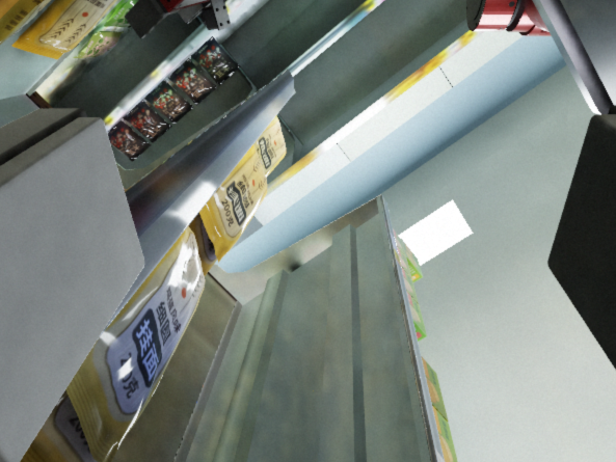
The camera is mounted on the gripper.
Input: Could you figure out which of the surface at (278, 147) and the surface at (567, 262) is farther away? Answer in a sentence.
Output: It would be the surface at (278, 147).
Input: Could you estimate how far the surface at (114, 128) is from the camera? Tell me briefly.
Output: 72.8 inches from the camera.
Input: What is the depth value of the surface at (20, 7)? Answer in a sentence.
Output: It's roughly 20.5 inches from the lens.
